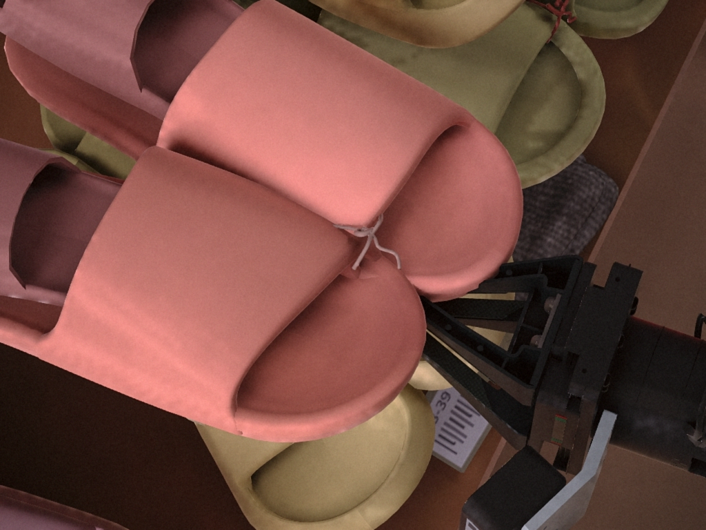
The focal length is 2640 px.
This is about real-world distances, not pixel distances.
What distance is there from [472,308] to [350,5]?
172 millimetres

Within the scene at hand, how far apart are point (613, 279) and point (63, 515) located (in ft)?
0.943

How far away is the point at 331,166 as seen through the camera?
115.5 centimetres

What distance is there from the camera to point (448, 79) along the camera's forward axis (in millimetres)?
1355

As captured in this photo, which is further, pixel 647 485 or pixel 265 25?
pixel 647 485

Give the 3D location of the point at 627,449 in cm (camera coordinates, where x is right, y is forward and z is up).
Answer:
(12.0, 115.7, -8.1)

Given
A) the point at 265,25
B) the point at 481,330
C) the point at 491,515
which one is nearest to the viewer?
the point at 491,515

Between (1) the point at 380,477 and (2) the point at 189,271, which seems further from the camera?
(1) the point at 380,477

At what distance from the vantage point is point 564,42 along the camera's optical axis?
1.379m

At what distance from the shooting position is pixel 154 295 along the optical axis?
111.2cm

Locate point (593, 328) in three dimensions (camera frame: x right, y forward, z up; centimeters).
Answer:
(10.2, 111.9, -2.7)

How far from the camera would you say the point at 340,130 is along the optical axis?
1.161 metres

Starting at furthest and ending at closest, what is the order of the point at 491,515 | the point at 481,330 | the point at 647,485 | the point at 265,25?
the point at 647,485 > the point at 481,330 > the point at 265,25 > the point at 491,515

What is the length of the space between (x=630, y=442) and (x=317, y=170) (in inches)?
7.11

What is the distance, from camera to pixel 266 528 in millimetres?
1341

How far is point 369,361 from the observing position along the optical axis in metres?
1.134

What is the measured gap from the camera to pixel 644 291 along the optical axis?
2.234 metres

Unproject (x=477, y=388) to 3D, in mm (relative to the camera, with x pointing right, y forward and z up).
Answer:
(56, 1179, -55)

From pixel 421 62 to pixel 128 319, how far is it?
0.301 m

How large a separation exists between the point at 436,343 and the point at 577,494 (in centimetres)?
10.9

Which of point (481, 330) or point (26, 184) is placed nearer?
point (26, 184)

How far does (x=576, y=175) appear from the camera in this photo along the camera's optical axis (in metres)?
1.436

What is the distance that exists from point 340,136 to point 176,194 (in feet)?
0.265
